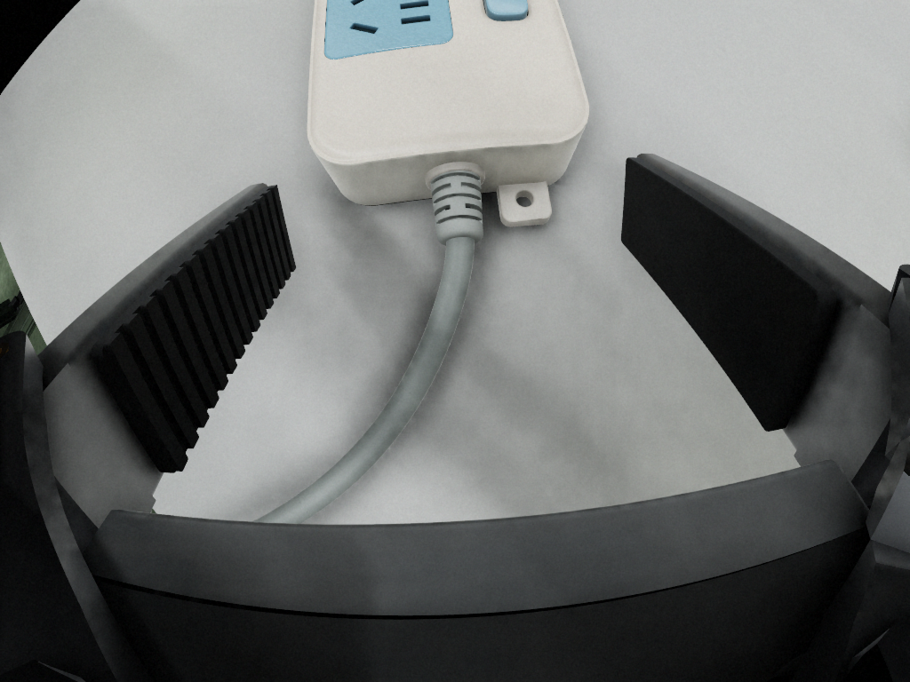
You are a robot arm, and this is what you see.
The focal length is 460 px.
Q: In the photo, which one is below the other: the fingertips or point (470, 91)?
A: The fingertips
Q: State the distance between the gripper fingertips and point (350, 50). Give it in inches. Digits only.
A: 1.9
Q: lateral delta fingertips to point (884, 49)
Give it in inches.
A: right: 8.9
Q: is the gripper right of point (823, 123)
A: No
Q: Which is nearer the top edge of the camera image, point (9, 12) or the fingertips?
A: Point (9, 12)
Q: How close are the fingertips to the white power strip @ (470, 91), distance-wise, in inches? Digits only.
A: 1.0
